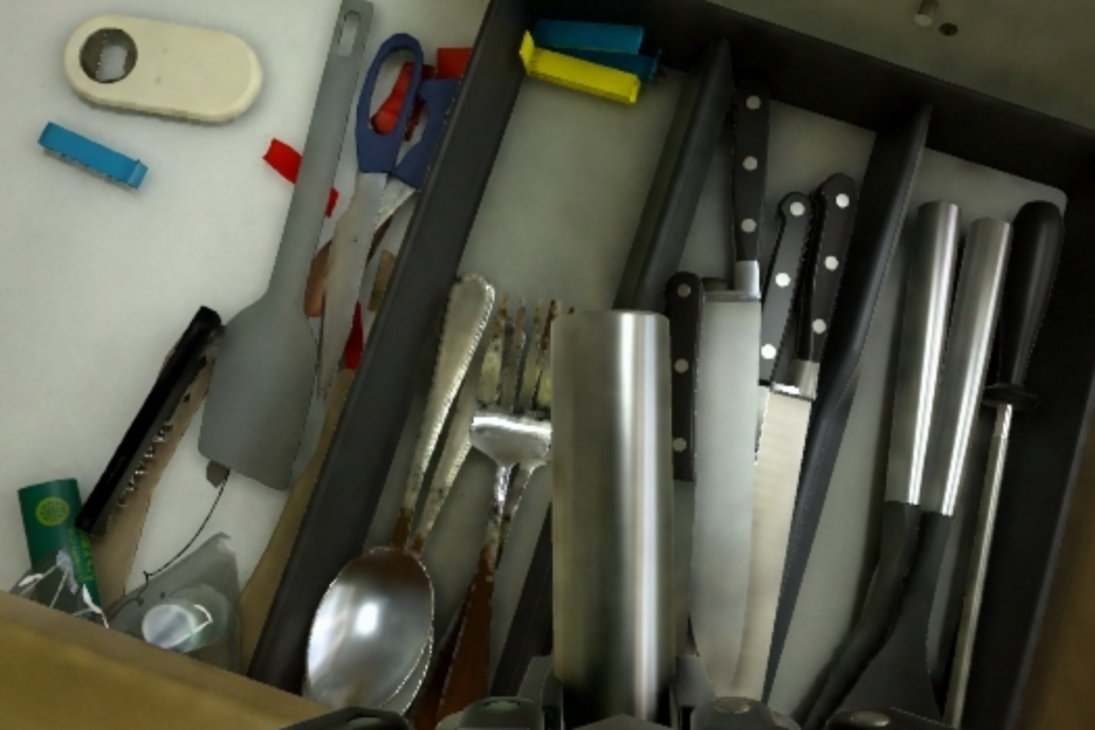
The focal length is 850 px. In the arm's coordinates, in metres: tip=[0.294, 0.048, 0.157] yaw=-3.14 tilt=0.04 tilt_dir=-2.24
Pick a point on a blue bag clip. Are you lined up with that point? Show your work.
Blue bag clip: at (555, 36)
Spot straight below the gripper: (602, 572)
Offset right in the picture ~ -0.027 m
Offset up in the picture ~ 0.277 m
Picture right, in the arm's axes = (cos(yaw), sin(yaw)) = (cos(-3.14), sin(-3.14)) = (-1.000, -0.002)
Picture up, in the arm's axes = (-sin(yaw), cos(yaw)) = (0.002, -1.000)
Move = offset right * picture right + offset up * picture up = -0.027 * (-1.000, -0.002) + 0.277 * (0.002, -1.000) = (0.028, -0.277) m
Target = tip + move = (0.294, 0.048) + (0.028, -0.277) = (0.322, -0.229) m
Length of the move = sqrt(0.028**2 + (-0.277)**2) = 0.278 m
Lined up (within 0.02 m)? 0.278 >= 0.02, so no
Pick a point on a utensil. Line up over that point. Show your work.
Utensil: at (939, 217)
Spot straight below the gripper: (602, 572)
Offset right in the picture ~ 0.171 m
Offset up in the picture ~ 0.180 m
Picture right, in the arm's axes = (cos(yaw), sin(yaw)) = (cos(-3.14), sin(-3.14)) = (-1.000, -0.002)
Picture up, in the arm's axes = (-sin(yaw), cos(yaw)) = (0.002, -1.000)
Move = offset right * picture right + offset up * picture up = 0.171 * (-1.000, -0.002) + 0.180 * (0.002, -1.000) = (-0.171, -0.180) m
Target = tip + move = (0.294, 0.048) + (-0.171, -0.180) = (0.123, -0.132) m
Length of the move = sqrt((-0.171)**2 + (-0.180)**2) = 0.248 m
Lined up already (within 0.02 m)? 0.248 >= 0.02, so no
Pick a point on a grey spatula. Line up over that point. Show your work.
Grey spatula: at (272, 330)
Spot straight below the gripper: (602, 572)
Offset right in the picture ~ -0.173 m
Offset up in the picture ~ 0.122 m
Picture right, in the arm's axes = (cos(yaw), sin(yaw)) = (cos(-3.14), sin(-3.14)) = (-1.000, -0.002)
Picture up, in the arm's axes = (-sin(yaw), cos(yaw)) = (0.002, -1.000)
Move = offset right * picture right + offset up * picture up = -0.173 * (-1.000, -0.002) + 0.122 * (0.002, -1.000) = (0.173, -0.122) m
Target = tip + move = (0.294, 0.048) + (0.173, -0.122) = (0.467, -0.074) m
Length of the move = sqrt(0.173**2 + (-0.122)**2) = 0.212 m
Lined up already (within 0.02 m)? 0.212 >= 0.02, so no
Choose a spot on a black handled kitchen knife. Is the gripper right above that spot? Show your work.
Black handled kitchen knife: at (839, 213)
Spot straight below the gripper: (602, 572)
Offset right in the picture ~ 0.120 m
Offset up in the picture ~ 0.182 m
Picture right, in the arm's axes = (cos(yaw), sin(yaw)) = (cos(-3.14), sin(-3.14)) = (-1.000, -0.002)
Picture up, in the arm's axes = (-sin(yaw), cos(yaw)) = (0.002, -1.000)
Move = offset right * picture right + offset up * picture up = 0.120 * (-1.000, -0.002) + 0.182 * (0.002, -1.000) = (-0.120, -0.182) m
Target = tip + move = (0.294, 0.048) + (-0.120, -0.182) = (0.174, -0.134) m
Length of the move = sqrt((-0.120)**2 + (-0.182)**2) = 0.218 m
Lined up (within 0.02 m)? 0.218 >= 0.02, so no
